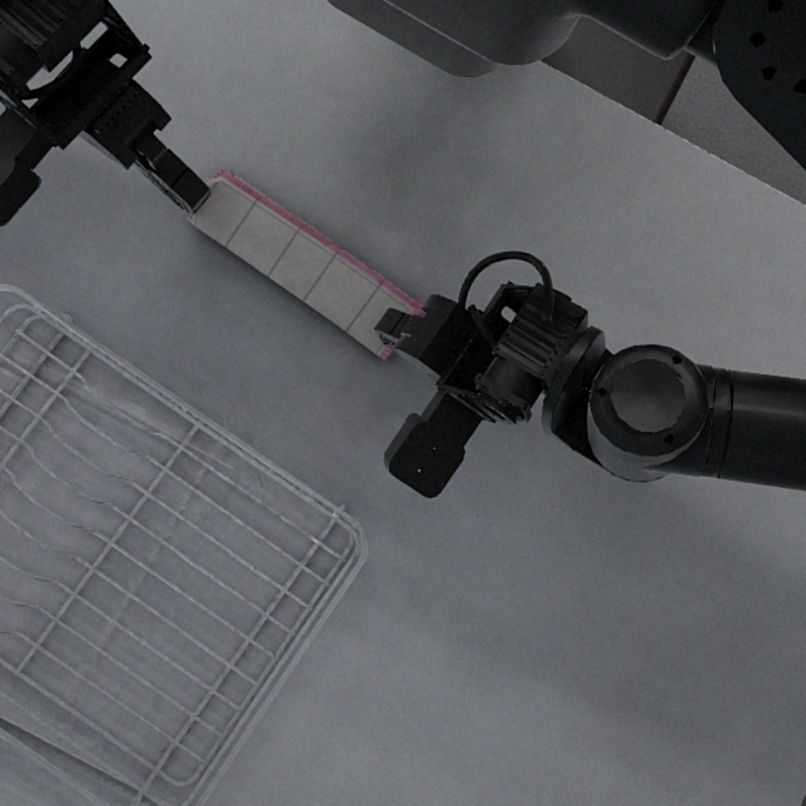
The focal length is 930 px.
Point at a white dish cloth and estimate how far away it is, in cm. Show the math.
Pixel: (262, 244)
Edge pixels: (284, 287), (322, 234)
Size in pixels = √((322 - 284)² + (287 - 234)²) = 65 px
Real size ≈ 6.3 cm
Distance from the camera = focal length × real size / size in pixels = 930 × 6.3 / 65 = 90.1 cm
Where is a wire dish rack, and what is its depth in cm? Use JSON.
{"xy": [60, 326], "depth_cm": 84.2}
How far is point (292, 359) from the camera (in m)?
0.904
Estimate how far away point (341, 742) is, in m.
0.871
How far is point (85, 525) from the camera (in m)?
0.875
